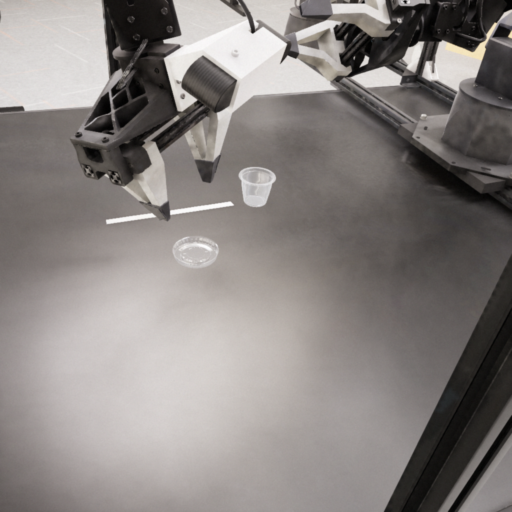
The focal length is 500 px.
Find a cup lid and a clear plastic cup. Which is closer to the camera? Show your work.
Cup lid: at (198, 249), depth: about 51.8 cm
Clear plastic cup: at (263, 181), depth: about 60.8 cm
Compare the depths: 51.8 < 60.8
Closer to the camera: cup lid
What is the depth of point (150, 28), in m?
0.35
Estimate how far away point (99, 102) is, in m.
0.40
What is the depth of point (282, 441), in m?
0.36
